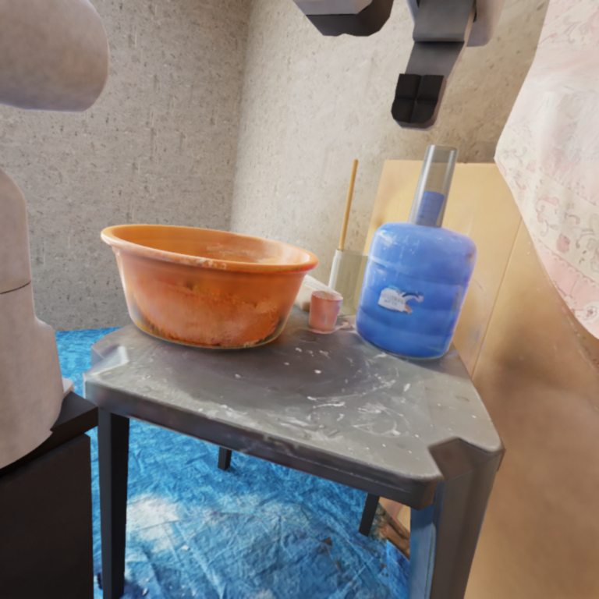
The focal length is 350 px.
Q: how much further back is the blue water jug at [416, 288] compared to the orange basin at [263, 290]
A: 0.101 metres.
Q: For this image, determine the depth of the pink cup at [322, 313].
A: 0.858 metres.
Q: Let me know the depth of the clear cup at [437, 177].
A: 0.739 metres.
Q: I'm trying to tell which is farther from the camera, the surface at [521, 51] or the surface at [43, 526].
A: The surface at [521, 51].
Q: In the actual world, the surface at [484, 151] is how far from the pink cup at [322, 313]?
A: 0.685 metres.
Q: The blue water jug at [416, 288] to the clear cup at [437, 177], how far?
A: 0.241 metres.
